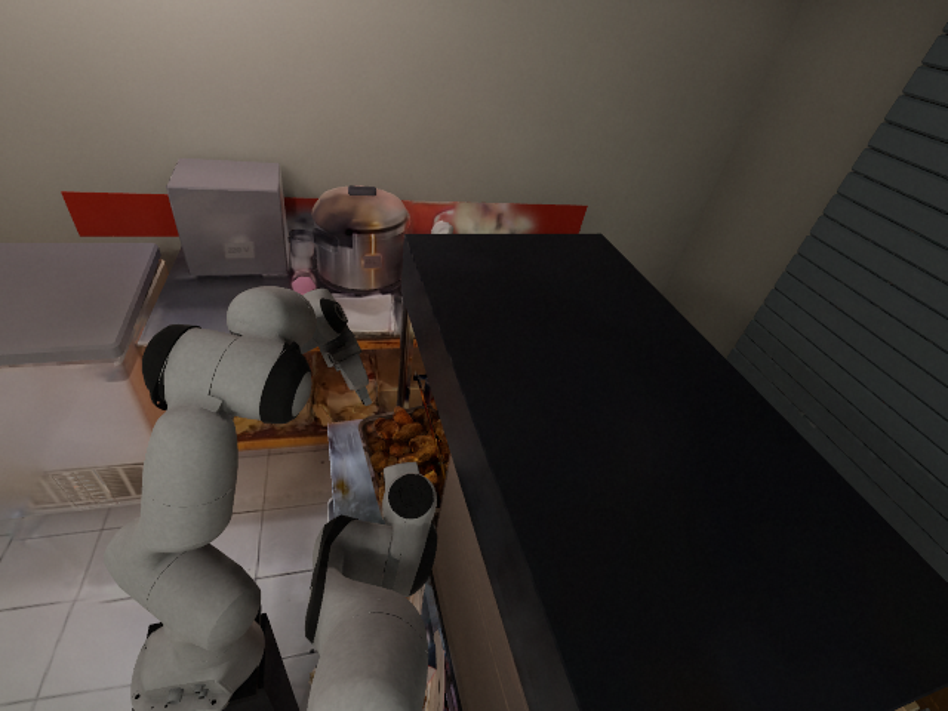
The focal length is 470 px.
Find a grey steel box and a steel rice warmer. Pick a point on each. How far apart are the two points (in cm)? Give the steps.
Grey steel box: at (237, 221), depth ≈ 183.2 cm
Steel rice warmer: at (369, 214), depth ≈ 183.1 cm
Difference across the image ≈ 51.2 cm
Depth difference = 183.2 - 183.1 = 0.1 cm
Total distance = √(difference across the image² + depth difference²) = √(51.2² + 0.1²) = 51.2 cm
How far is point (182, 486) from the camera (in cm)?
58.1
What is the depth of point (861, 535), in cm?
55.5
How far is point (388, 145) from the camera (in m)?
2.118
